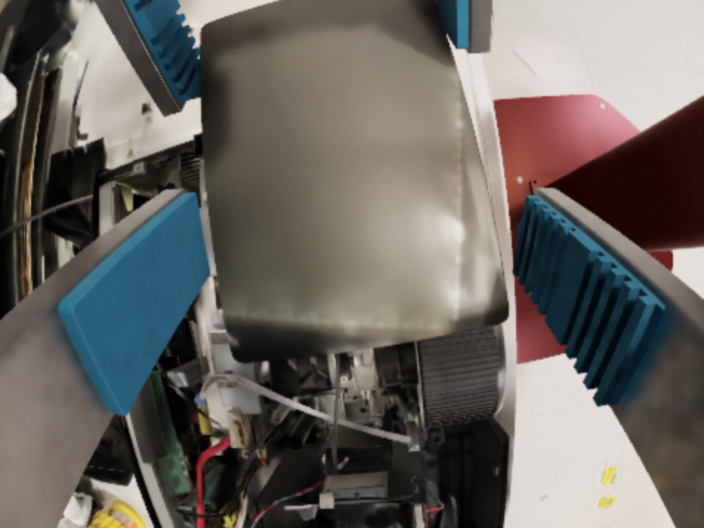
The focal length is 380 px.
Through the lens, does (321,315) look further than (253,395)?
No

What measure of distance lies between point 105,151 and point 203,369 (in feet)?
0.743

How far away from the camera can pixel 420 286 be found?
86 mm

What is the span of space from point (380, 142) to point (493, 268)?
0.040 metres

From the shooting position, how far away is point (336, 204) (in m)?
0.088

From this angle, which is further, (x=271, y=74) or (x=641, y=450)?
(x=271, y=74)

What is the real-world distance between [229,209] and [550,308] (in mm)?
78

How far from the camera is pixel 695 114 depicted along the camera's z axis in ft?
0.708

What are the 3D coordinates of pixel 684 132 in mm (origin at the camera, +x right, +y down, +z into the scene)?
(311, -117, 239)

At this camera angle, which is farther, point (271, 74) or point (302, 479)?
point (302, 479)

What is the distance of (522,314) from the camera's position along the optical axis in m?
0.647

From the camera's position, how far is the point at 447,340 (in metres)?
0.161

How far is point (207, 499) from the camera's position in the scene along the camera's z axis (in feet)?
0.663

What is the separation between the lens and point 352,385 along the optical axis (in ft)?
0.645

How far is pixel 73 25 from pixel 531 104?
78.0 centimetres

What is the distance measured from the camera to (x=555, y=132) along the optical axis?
25.16 inches

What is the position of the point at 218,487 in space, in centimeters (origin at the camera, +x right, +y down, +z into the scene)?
(-9.3, 15.5, 21.8)
